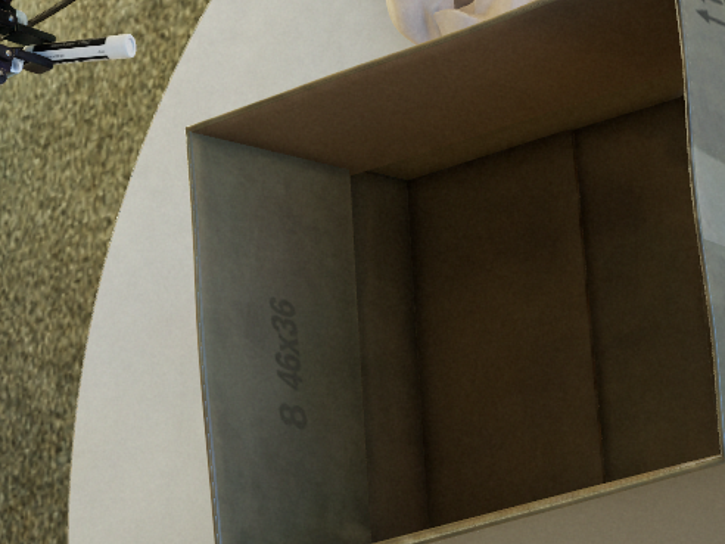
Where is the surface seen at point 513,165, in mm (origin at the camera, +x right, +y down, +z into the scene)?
(120, -84, 2660)

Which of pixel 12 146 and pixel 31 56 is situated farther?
pixel 12 146

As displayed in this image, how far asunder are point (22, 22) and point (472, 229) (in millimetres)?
393

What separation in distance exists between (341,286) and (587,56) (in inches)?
12.25

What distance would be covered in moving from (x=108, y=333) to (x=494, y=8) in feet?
1.666

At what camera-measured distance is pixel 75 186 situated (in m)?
4.074

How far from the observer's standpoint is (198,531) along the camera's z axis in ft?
9.354

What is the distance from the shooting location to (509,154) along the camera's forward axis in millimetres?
2665

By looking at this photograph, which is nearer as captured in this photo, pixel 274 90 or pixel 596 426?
pixel 596 426

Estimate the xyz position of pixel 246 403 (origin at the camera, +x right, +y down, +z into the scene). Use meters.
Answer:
(-0.087, 0.098, 2.521)

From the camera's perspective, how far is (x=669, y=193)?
255.8cm

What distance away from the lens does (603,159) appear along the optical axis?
2.605 m

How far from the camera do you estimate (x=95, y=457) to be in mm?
2947

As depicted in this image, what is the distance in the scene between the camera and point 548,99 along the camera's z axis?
2514mm

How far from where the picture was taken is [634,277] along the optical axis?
2.568m

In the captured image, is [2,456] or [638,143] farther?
[2,456]

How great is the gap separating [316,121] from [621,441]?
1.101 feet
